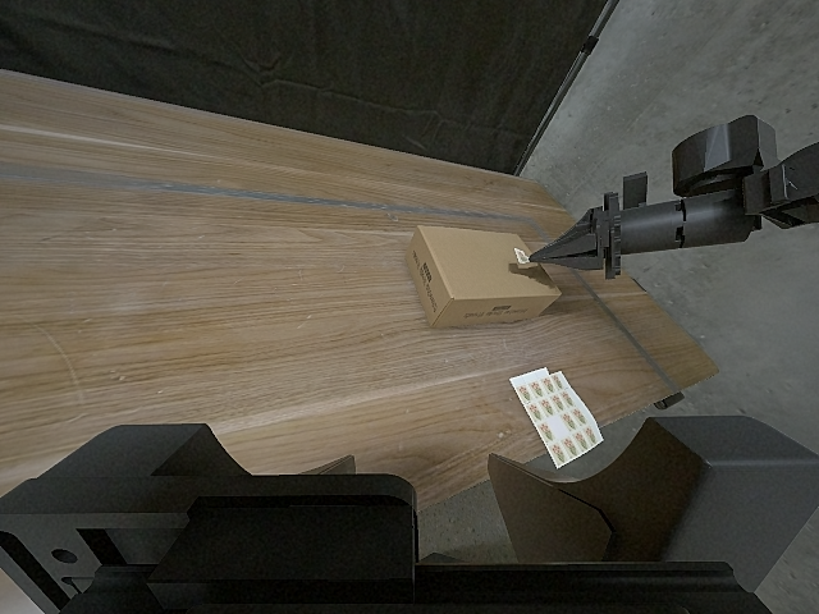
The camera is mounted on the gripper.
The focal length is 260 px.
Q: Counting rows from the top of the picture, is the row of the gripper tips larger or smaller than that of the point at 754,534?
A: Smaller
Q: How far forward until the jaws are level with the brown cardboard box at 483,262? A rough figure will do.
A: 11 inches
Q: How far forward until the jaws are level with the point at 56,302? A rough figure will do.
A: 5 inches
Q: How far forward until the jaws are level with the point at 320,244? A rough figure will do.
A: 12 inches
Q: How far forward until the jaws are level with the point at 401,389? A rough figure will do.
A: 6 inches
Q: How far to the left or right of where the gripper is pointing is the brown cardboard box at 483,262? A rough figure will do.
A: Right 4 inches
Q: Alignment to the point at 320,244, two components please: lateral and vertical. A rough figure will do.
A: Left 6 inches, up 3 inches
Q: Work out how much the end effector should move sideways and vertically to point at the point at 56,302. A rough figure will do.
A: Left 13 inches, up 2 inches
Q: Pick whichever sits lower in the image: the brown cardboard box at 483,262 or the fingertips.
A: The fingertips
